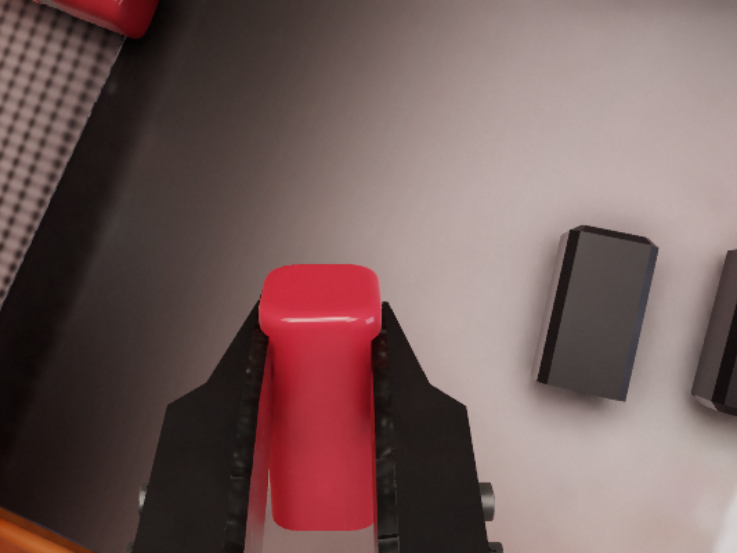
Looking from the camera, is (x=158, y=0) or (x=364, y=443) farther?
(x=158, y=0)

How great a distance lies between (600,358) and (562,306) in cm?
1.5

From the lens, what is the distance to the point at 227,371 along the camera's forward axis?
0.410 ft

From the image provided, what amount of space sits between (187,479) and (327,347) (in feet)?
0.112

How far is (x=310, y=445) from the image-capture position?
141 millimetres

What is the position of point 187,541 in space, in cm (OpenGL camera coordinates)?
(-2.2, -3.3, -9.9)

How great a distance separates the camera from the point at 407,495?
0.345ft

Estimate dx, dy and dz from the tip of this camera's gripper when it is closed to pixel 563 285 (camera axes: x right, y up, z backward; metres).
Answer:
(0.054, 0.004, -0.040)

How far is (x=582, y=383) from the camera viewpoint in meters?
0.189

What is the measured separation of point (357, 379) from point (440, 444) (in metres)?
0.026

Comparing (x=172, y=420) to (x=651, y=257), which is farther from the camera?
(x=651, y=257)

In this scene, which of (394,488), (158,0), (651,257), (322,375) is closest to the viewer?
(394,488)

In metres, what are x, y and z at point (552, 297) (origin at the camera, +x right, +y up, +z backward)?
(0.045, -0.005, -0.198)

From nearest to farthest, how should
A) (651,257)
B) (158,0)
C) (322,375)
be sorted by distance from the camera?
(322,375), (651,257), (158,0)

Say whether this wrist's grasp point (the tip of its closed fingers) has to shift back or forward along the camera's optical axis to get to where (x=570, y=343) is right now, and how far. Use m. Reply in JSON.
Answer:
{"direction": "forward", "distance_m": 0.039}

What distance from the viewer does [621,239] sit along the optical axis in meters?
0.189

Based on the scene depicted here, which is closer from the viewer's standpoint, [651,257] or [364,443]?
[364,443]

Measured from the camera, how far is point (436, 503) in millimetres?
104

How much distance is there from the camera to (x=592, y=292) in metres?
0.190

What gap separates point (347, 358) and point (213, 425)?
0.027 metres

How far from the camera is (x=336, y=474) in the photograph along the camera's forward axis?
0.144 metres

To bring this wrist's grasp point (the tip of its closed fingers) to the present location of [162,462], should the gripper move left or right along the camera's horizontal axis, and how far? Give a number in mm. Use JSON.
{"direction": "left", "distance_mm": 20}

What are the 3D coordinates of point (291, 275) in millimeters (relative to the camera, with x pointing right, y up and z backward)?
(-14, 0, -141)

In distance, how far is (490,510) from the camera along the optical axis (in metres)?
0.114

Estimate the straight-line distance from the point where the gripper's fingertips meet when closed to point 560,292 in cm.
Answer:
6.7
